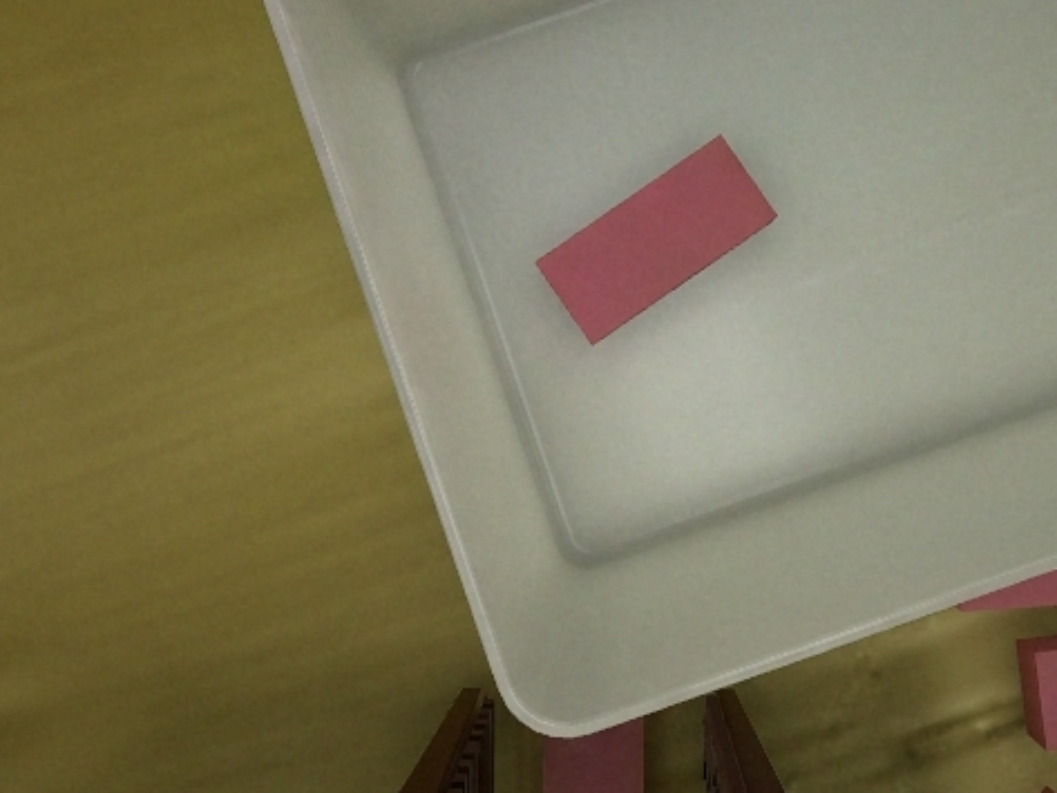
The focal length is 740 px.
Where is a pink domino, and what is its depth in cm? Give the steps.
Pixel: (691, 195)
Edge pixels: (563, 304), (748, 176)
Size in pixels = √((748 − 563)² + (304 − 176)²) = 225 px
Real size ≈ 4.5 cm
Distance from the camera = focal length × real size ÷ size in pixels = 740 × 4.5 ÷ 225 = 14.8 cm
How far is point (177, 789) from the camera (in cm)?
15.5
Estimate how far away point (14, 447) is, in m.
0.156
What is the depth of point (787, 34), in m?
0.155
